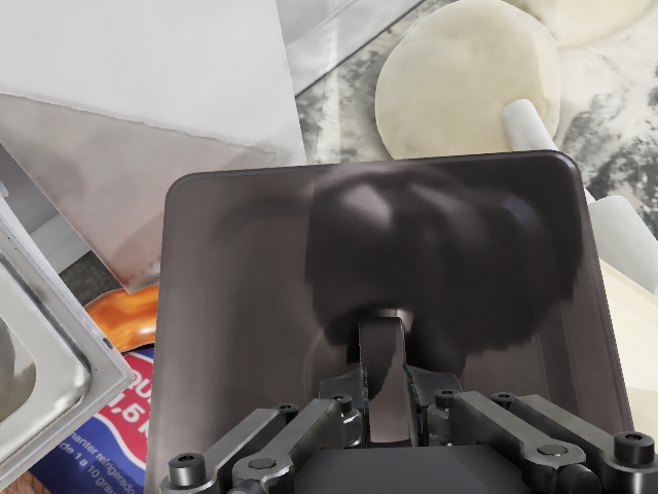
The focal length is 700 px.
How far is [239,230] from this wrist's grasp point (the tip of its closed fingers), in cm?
7.4

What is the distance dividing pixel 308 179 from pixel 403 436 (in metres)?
0.102

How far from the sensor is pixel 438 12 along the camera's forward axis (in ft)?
2.095

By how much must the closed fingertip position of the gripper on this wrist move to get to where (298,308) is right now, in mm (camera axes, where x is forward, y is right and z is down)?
(5, -29, -22)

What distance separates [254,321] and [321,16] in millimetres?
525

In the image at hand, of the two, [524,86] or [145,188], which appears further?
[524,86]

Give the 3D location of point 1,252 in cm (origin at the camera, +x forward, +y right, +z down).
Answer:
(28.3, -13.3, 0.2)

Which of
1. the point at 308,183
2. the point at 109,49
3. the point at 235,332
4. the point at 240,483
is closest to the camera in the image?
the point at 240,483

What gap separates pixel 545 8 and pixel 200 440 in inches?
21.73

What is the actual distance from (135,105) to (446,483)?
0.337m

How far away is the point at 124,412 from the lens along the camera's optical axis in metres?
0.488

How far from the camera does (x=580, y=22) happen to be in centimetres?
64.2

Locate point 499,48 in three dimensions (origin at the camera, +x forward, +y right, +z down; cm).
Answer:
(58.9, 14.4, -16.7)

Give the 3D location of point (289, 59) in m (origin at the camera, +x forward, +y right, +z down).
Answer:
(0.686, -0.039, -0.185)

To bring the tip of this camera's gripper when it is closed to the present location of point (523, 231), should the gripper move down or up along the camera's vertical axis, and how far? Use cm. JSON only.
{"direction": "up", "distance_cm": 4.9}

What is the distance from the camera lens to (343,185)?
0.265 metres

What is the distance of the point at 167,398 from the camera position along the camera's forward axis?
23.6cm

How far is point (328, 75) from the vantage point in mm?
673

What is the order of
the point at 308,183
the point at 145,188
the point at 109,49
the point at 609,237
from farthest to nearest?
1. the point at 609,237
2. the point at 145,188
3. the point at 109,49
4. the point at 308,183

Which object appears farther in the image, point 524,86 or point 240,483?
point 524,86

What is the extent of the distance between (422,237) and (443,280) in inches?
0.71

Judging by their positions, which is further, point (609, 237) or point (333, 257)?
point (609, 237)

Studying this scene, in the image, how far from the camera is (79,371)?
0.900 feet

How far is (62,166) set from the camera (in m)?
0.402

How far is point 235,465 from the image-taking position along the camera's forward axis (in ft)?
0.413

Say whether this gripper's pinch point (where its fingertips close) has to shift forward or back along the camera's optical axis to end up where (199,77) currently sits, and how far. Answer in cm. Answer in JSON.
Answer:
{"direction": "forward", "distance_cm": 19.5}

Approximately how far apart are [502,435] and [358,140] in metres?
0.518
